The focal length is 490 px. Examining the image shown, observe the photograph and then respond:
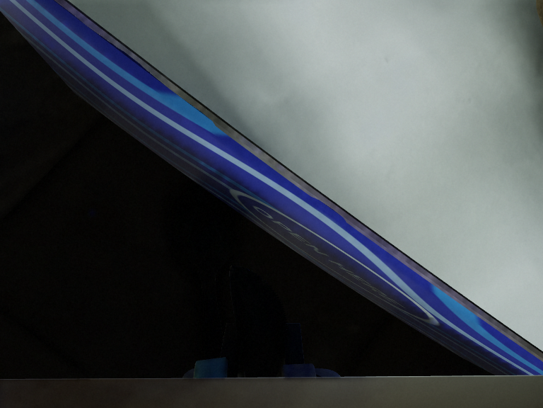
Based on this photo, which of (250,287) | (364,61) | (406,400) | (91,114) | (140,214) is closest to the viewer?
(406,400)

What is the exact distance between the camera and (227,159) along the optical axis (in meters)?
0.107

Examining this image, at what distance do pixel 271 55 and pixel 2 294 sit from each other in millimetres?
221

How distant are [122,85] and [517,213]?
1.065ft

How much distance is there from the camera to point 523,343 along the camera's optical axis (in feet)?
0.332

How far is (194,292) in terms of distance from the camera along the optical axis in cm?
31.5

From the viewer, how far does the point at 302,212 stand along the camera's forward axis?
109 mm

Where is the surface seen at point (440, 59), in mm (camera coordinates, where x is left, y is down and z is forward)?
(-116, -99, 339)

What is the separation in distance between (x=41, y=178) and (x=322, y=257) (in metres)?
0.199

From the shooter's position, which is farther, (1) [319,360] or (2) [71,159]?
(1) [319,360]

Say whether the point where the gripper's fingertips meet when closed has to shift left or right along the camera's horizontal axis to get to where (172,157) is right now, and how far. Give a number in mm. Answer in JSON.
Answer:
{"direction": "left", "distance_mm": 34}

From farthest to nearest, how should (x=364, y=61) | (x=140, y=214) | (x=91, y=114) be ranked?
(x=364, y=61), (x=140, y=214), (x=91, y=114)

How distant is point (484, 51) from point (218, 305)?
25.3 centimetres

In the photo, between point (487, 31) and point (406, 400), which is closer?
point (406, 400)

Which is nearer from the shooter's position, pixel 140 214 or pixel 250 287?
pixel 250 287

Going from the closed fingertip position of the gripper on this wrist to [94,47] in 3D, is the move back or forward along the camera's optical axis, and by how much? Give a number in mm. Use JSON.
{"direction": "back", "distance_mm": 112}

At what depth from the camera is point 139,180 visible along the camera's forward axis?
306mm

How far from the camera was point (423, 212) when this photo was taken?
0.341 meters

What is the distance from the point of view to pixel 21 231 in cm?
29.6

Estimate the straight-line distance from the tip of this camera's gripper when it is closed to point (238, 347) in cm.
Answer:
2.5

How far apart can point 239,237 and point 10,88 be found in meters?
0.164

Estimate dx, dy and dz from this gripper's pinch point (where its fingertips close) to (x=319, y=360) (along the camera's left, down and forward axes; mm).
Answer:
(-35, 47, 130)

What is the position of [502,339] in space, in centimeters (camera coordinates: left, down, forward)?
(-4.8, 2.8, 10.3)

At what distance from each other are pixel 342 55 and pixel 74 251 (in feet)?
0.696

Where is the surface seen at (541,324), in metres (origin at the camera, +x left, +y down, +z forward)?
(-0.198, 0.088, 0.360)

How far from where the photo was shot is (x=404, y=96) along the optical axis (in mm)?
335

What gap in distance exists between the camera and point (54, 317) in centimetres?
30.1
